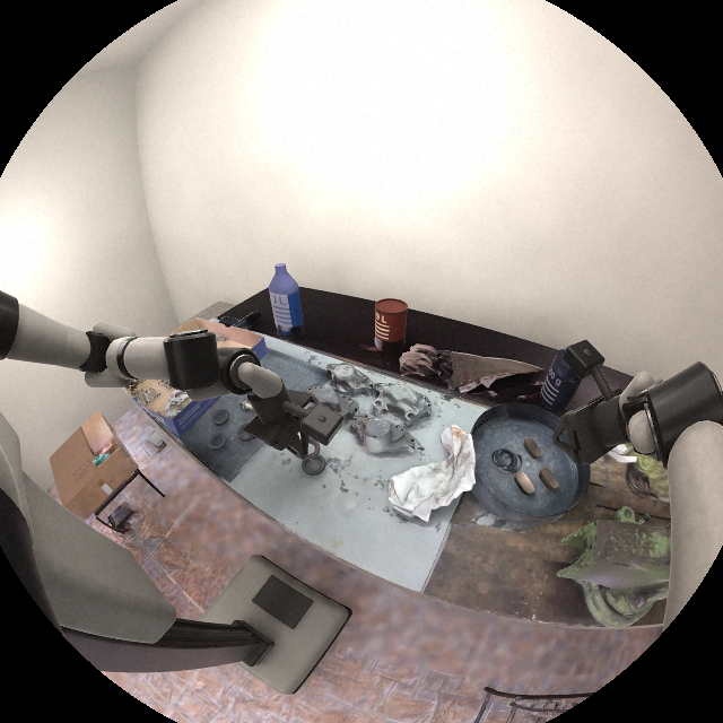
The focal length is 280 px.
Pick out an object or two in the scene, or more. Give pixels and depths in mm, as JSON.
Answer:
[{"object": "large carton", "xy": [79, 494], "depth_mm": 721}, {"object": "grey brake caliper", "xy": [386, 435], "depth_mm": 474}, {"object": "green bench vice", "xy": [595, 572], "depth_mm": 193}, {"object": "cardboard parts tray", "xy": [182, 423], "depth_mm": 513}, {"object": "dark mat", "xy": [217, 460], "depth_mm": 475}, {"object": "white rag", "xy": [444, 476], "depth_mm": 439}]

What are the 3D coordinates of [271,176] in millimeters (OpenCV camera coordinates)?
(-360, -740, 911)

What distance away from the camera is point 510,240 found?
680 millimetres

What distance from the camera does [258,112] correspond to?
746 millimetres

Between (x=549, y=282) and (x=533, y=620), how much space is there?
2.714 ft

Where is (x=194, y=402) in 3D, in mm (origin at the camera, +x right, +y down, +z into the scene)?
(-366, 91, 536)

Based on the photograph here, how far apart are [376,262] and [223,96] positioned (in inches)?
43.18

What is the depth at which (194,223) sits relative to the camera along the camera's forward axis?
1.274 meters

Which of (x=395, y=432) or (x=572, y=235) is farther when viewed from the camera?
(x=572, y=235)

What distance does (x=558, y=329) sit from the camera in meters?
0.739

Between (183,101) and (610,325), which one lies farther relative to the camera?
(183,101)

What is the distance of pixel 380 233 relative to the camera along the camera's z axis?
86.9 centimetres

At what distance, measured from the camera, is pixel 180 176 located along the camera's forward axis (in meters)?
1.121

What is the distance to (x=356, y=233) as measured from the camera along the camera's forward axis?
909 millimetres

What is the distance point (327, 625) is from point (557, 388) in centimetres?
107.5

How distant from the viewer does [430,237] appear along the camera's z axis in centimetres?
79.8

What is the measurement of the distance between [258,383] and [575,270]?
85.6 centimetres

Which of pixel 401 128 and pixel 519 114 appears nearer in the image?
pixel 519 114
